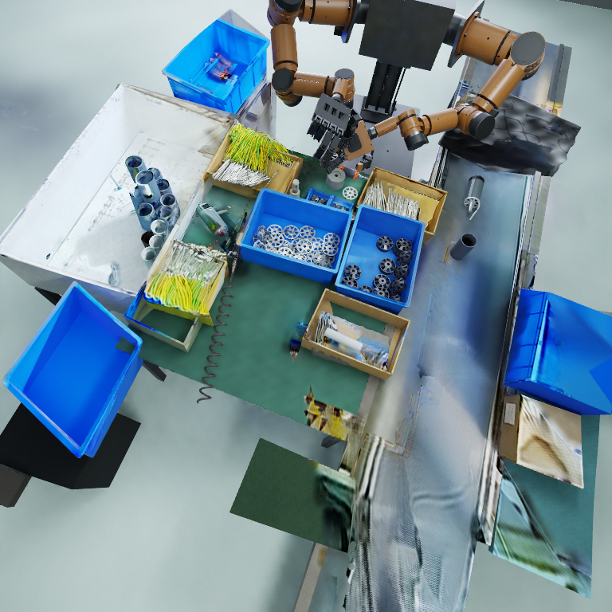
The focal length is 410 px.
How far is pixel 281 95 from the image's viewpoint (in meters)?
1.731

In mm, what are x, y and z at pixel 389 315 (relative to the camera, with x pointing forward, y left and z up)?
(1663, -337, -40)

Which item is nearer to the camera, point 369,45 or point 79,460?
point 79,460

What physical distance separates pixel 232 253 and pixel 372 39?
1.106m

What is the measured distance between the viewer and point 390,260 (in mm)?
1819

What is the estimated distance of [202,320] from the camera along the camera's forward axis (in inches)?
63.55

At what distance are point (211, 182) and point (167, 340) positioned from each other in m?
0.774

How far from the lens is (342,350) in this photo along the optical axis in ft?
5.321

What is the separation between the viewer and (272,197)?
1778mm

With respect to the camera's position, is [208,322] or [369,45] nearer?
[208,322]

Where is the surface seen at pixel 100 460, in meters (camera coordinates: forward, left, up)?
(1.724, 0.861, -0.647)

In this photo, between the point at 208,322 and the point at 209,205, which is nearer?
the point at 208,322

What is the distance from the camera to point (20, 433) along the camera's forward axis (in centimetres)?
161.6

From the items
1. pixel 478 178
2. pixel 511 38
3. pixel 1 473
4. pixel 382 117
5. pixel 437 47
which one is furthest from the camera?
pixel 382 117

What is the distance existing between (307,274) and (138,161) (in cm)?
90.6

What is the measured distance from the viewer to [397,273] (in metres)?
1.756

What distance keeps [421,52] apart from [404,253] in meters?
0.874

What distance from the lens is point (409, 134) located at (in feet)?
5.440

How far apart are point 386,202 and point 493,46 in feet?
2.378

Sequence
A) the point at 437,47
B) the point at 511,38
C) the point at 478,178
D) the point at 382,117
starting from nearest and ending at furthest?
the point at 511,38
the point at 437,47
the point at 478,178
the point at 382,117

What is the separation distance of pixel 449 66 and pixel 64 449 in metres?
2.248

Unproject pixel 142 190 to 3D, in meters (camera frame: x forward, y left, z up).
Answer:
(1.770, 0.705, 0.499)

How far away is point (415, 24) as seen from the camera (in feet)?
5.522
